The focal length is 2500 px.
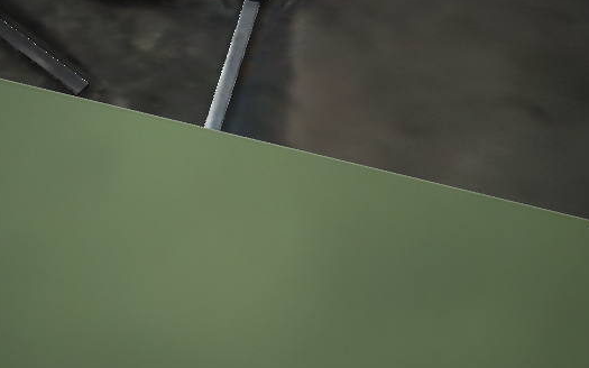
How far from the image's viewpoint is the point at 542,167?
193.6cm

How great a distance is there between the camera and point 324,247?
94.9 cm

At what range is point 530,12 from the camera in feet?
6.60

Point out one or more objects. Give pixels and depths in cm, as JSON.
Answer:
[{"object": "flat file", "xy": [66, 75], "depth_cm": 202.3}, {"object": "long steel wrench", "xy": [237, 43], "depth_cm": 202.3}]

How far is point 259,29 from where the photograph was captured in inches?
80.06

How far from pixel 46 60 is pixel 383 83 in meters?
0.28

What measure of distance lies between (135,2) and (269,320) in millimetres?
1149

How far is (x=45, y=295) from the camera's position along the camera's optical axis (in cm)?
95.0

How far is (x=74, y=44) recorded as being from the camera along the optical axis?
2.04 m

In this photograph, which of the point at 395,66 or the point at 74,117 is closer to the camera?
the point at 74,117

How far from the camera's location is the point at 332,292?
3.080 ft

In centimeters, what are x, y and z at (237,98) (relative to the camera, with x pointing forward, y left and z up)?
(200.1, 4.6, 6.9)

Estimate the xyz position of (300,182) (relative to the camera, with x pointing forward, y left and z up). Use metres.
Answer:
(0.965, -0.002, 0.001)

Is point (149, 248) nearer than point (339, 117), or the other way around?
point (149, 248)

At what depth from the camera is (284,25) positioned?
203.3 centimetres

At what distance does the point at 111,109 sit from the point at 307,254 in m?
0.10

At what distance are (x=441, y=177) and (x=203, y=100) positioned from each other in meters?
0.21
